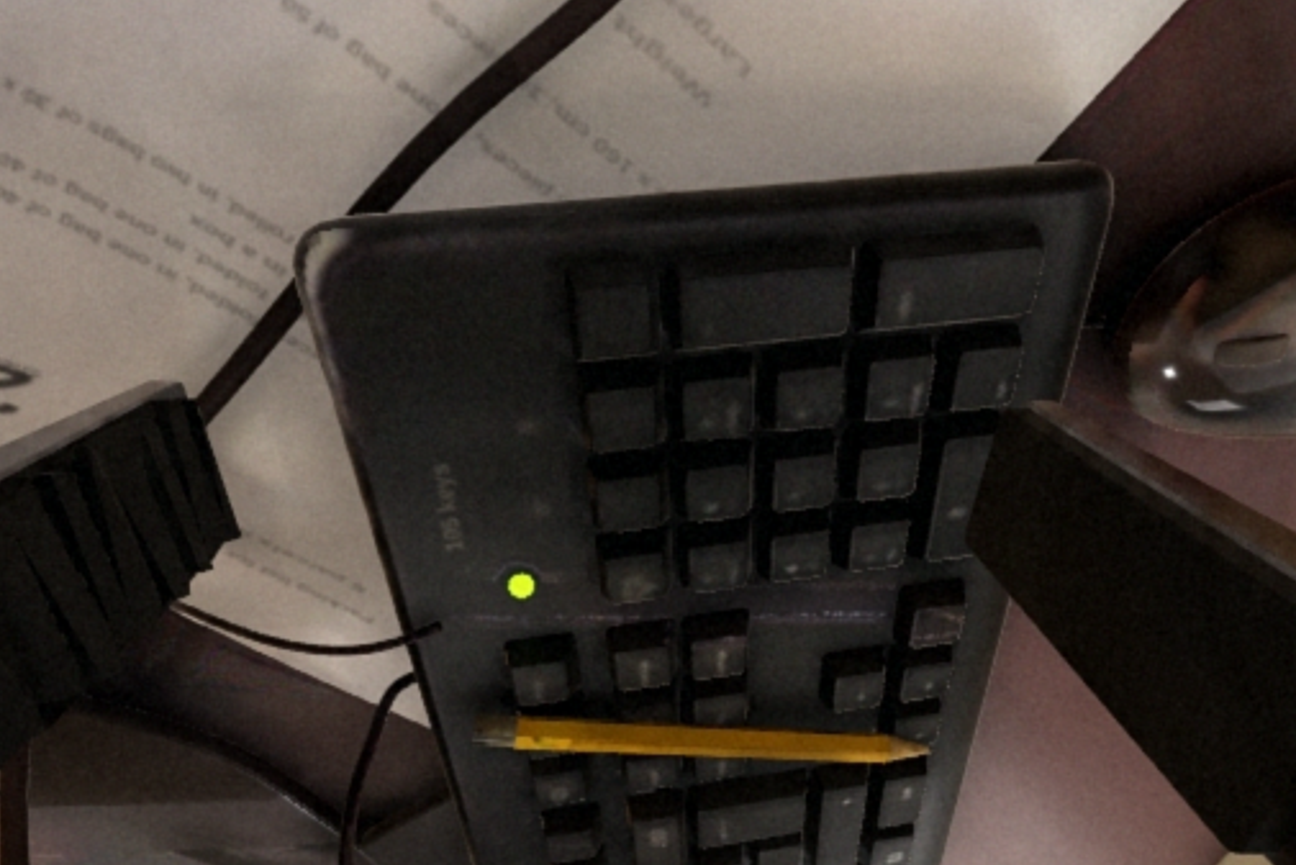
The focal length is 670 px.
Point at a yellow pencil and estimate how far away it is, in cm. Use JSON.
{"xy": [547, 732], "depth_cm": 16.3}
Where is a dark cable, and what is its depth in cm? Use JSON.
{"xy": [545, 50], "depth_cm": 13.0}
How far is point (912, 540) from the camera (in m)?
0.16
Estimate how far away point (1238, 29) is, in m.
0.14
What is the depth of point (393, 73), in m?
0.14
